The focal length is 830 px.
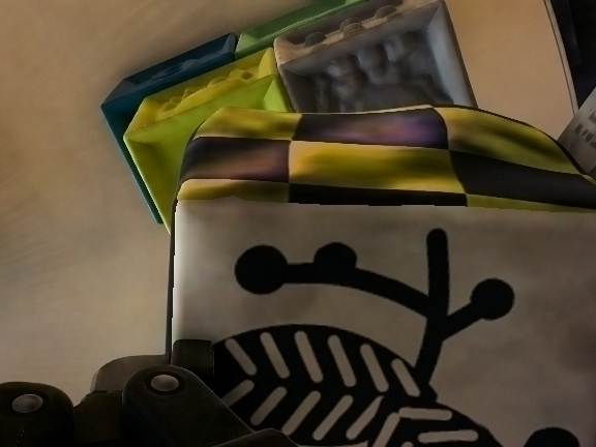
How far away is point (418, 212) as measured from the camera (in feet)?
0.437

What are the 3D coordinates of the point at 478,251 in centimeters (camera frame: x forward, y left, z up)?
(13.4, -2.9, -0.5)

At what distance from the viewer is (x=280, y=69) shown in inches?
10.26

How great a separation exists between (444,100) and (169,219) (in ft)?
0.320

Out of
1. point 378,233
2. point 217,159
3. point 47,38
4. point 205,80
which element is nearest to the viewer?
point 378,233

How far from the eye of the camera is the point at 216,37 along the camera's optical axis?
36.4cm

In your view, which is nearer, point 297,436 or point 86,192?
point 297,436

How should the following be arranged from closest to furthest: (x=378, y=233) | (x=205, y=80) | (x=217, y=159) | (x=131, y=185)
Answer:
(x=378, y=233)
(x=217, y=159)
(x=205, y=80)
(x=131, y=185)

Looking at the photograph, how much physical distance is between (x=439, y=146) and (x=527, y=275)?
0.041 metres

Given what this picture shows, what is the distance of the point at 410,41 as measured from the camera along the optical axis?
0.261 meters

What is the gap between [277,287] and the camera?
0.442 ft

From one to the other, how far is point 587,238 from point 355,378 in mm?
43

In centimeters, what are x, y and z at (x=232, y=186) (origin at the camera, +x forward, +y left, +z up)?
(13.6, 1.1, 0.6)

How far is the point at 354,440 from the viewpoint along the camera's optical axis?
0.143 m

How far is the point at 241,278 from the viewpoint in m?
0.134

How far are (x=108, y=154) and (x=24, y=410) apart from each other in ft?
0.920

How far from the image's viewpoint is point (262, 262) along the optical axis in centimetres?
13.3

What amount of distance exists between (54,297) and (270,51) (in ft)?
0.592

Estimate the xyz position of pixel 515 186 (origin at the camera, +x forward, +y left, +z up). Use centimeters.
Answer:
(14.4, -3.7, 0.6)

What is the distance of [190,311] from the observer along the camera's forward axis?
0.137 metres

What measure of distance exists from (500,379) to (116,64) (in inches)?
10.65

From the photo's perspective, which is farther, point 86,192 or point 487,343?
point 86,192

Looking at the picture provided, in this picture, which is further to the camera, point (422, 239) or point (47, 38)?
point (47, 38)
